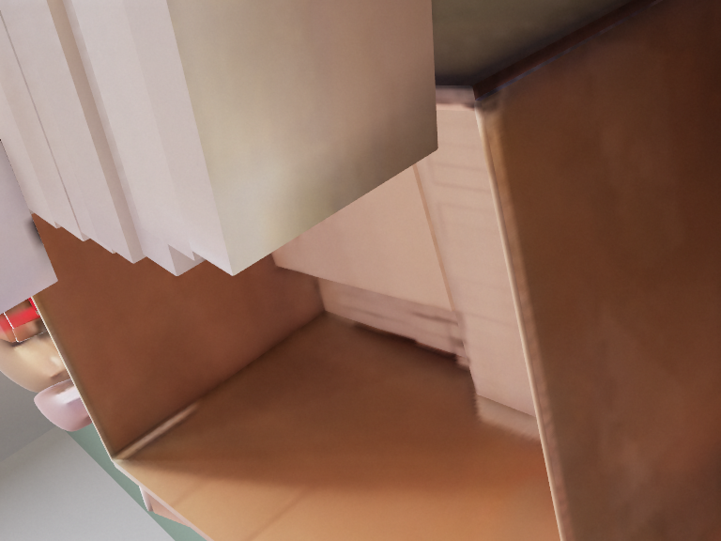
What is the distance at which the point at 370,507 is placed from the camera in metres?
0.71

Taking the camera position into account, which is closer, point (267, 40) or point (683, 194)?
point (267, 40)

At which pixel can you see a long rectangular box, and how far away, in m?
(114, 48), 0.125 m

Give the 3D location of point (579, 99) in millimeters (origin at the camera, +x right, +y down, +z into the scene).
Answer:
(75, -58, 286)

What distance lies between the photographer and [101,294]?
84.1cm

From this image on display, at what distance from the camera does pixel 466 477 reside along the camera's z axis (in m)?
0.70

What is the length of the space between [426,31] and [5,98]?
0.09 metres

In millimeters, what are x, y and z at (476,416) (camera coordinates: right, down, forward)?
(105, 133, 766)

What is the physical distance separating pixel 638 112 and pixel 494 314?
16.30 inches

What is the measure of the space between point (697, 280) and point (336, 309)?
652mm

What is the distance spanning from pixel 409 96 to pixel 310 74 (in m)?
0.03

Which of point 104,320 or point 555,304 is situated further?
point 104,320

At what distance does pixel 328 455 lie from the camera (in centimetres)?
78.2

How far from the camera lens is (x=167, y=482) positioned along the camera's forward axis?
0.82 metres

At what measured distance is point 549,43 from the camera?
27.6cm

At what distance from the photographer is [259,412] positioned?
0.87 metres

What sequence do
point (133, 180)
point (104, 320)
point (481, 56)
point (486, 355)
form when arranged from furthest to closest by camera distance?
point (104, 320) > point (486, 355) > point (481, 56) > point (133, 180)

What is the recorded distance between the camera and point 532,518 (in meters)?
0.65
